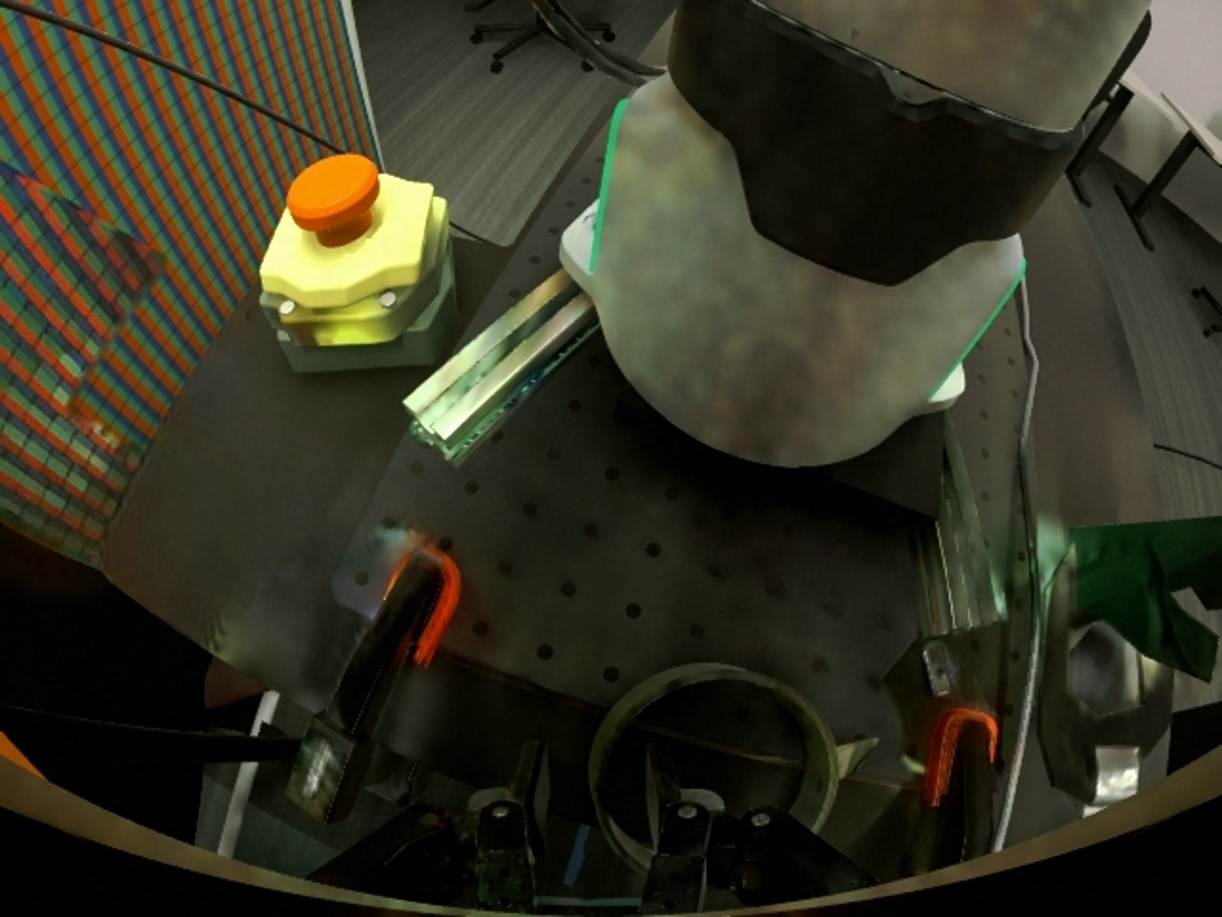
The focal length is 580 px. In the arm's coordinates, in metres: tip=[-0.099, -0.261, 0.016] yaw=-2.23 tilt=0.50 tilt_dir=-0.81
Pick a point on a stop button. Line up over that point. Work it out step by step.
Stop button: at (375, 276)
Where the gripper would land: (594, 762)
Error right in the picture ≈ -0.094 m
Error up in the picture ≈ 0.177 m
Picture right, in the arm's axes = (cos(yaw), sin(yaw)) = (cos(-2.23), sin(-2.23)) = (-0.612, -0.790)
Picture up, in the arm's axes = (-sin(yaw), cos(yaw)) = (0.790, -0.612)
Move = error right × picture right + error up × picture up = -0.094 × (-0.612, -0.790) + 0.177 × (0.790, -0.612) = (0.197, -0.034) m
New position = tip + move = (-0.099, -0.261) + (0.197, -0.034) = (0.098, -0.295) m
Distance to move = √(0.197² + (-0.034)²) = 0.200 m
Lined up to begin with (within 0.02 m)? 0.200 ≥ 0.02, so no
